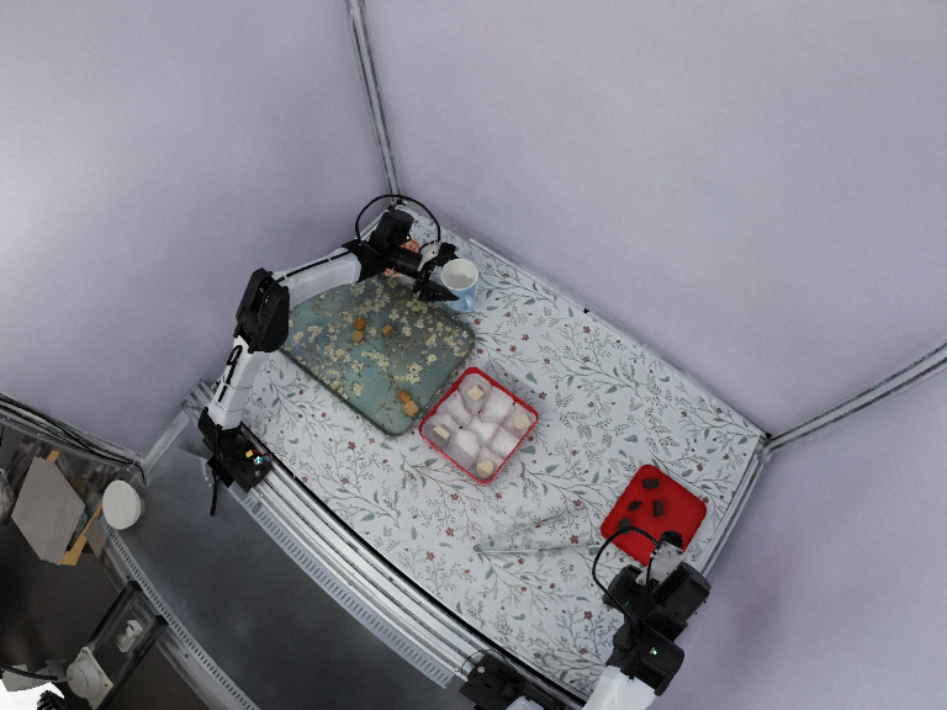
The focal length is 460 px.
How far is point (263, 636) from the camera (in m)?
0.78
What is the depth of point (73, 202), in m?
0.51
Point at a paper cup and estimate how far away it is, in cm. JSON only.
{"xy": [464, 385], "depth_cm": 98.4}
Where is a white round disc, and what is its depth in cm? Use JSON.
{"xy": [117, 502], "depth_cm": 86.6}
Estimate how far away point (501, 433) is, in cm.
94.5
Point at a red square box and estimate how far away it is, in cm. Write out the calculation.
Position in the image: (470, 369)
Edges: (442, 396), (515, 454)
Apparent size = sqrt((515 - 442)^2 + (454 - 396)^2) = 93 px
Real size: about 19.1 cm
Depth = focal length * real size / apparent size = 460 * 19.1 / 93 = 94.5 cm
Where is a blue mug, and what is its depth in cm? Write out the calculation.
Position in the image: (454, 276)
Edges: (459, 258), (459, 310)
Apparent size = 310 - 258 = 52 px
Real size: about 11.7 cm
Depth = focal length * real size / apparent size = 460 * 11.7 / 52 = 103.5 cm
